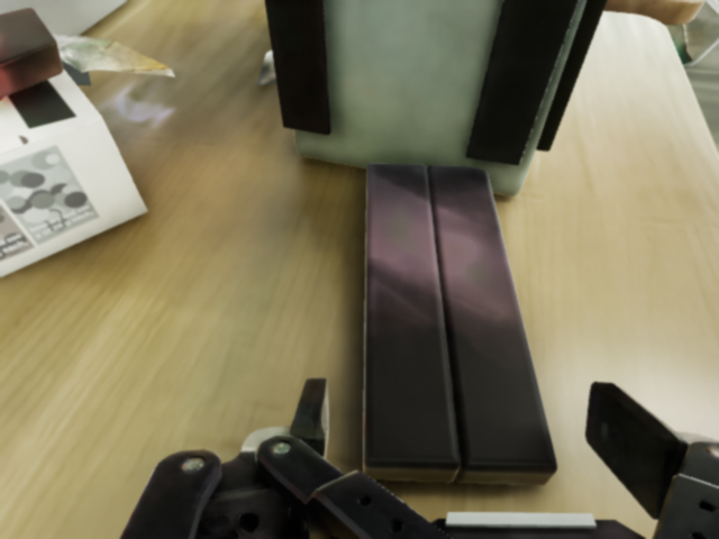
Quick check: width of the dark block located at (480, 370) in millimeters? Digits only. 64
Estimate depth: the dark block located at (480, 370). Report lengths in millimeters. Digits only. 173
